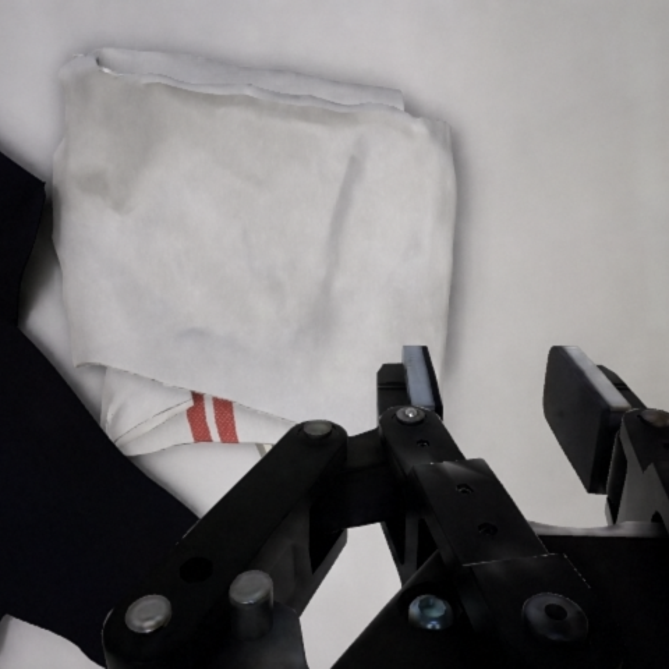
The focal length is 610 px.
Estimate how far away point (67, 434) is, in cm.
31.4
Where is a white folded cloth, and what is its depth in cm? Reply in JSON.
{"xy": [331, 205], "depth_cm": 25.0}
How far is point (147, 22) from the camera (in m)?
0.245
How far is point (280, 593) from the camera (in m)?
0.098
